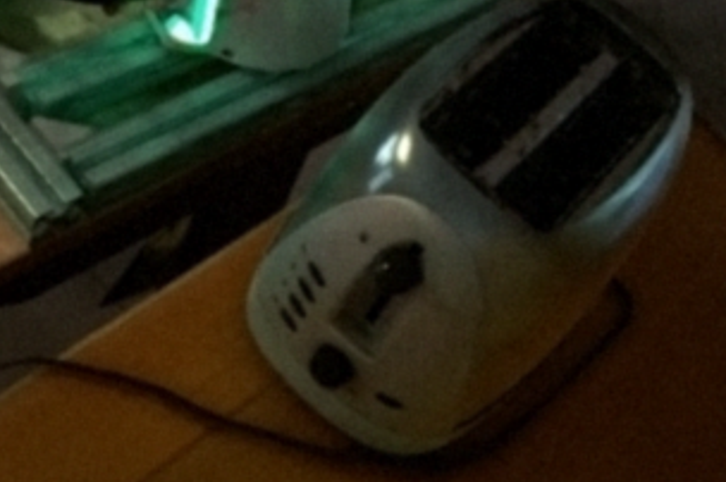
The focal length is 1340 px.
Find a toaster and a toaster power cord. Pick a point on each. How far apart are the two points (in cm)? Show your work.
Toaster: pixel (435, 199), depth ≈ 66.1 cm
Toaster power cord: pixel (435, 464), depth ≈ 77.0 cm
Gap across the image ≈ 15.8 cm
Depth gap = 77.0 − 66.1 = 10.9 cm
Total distance = √(gap across the image² + depth gap²) = √(15.8² + 10.9²) = 19.2 cm
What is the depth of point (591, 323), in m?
0.883
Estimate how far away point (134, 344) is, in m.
0.748
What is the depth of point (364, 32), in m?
1.104
